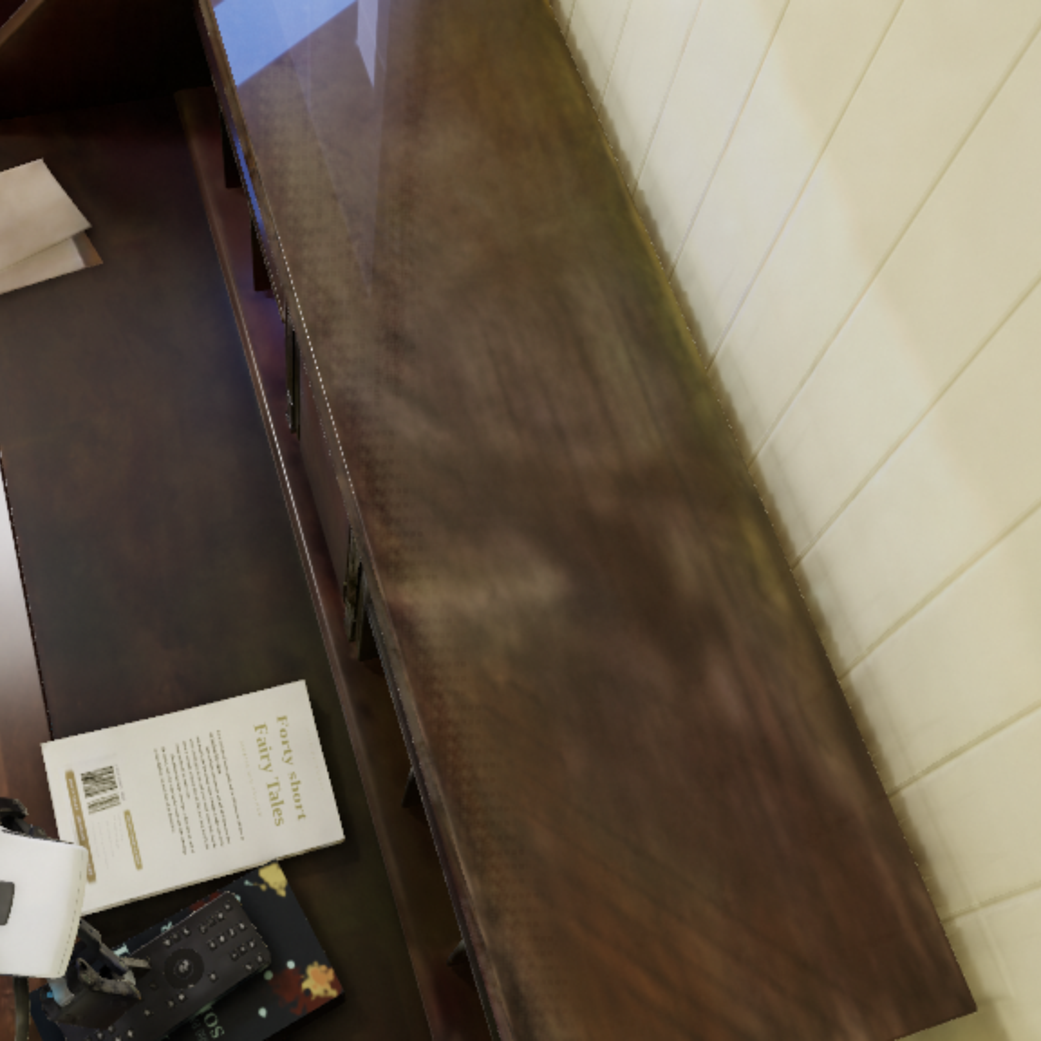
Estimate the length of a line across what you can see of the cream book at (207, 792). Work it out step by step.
Actual size ≈ 19.9 cm
Edge pixels: (57, 830), (325, 763)
Apparent size = √((325 - 57)² + (830 - 763)²) = 276 px
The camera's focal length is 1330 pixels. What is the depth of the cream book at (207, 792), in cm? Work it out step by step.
Distance from the camera = focal length × actual size / apparent size = 1330 × 19.9 / 276 = 95.9 cm
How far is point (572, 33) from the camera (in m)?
1.106
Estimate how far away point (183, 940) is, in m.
0.922
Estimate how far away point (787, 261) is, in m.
0.849
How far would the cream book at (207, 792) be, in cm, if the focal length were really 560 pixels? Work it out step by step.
Distance from the camera = focal length × actual size / apparent size = 560 × 19.9 / 276 = 40.4 cm
